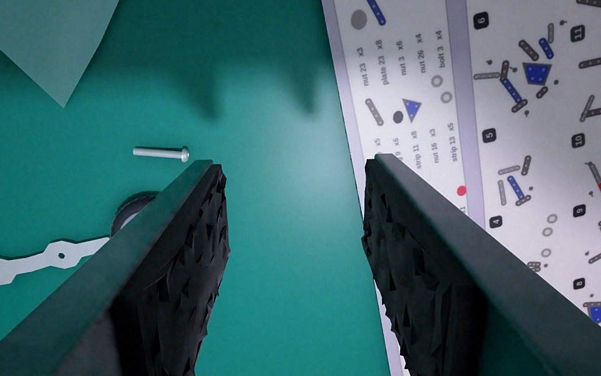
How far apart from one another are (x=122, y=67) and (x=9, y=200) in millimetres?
78

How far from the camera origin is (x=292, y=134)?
166 mm

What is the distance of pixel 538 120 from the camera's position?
164 millimetres

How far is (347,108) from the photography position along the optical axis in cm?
16.1

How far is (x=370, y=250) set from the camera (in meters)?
0.09

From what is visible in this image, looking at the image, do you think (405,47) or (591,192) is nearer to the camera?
(405,47)

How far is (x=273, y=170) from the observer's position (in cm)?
17.1

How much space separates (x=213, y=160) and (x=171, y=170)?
0.060 feet

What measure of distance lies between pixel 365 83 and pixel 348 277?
8.8cm

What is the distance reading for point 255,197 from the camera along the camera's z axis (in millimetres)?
174

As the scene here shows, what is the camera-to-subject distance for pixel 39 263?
0.585 ft

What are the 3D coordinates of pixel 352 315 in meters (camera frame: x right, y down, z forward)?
(0.025, 0.061, 0.195)

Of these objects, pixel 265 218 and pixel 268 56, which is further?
pixel 265 218

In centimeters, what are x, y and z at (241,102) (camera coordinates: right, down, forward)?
(-2.3, -3.4, 16.1)

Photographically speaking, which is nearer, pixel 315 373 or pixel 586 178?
pixel 586 178

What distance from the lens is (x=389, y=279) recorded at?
6.7cm

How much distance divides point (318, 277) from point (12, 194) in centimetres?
13.7
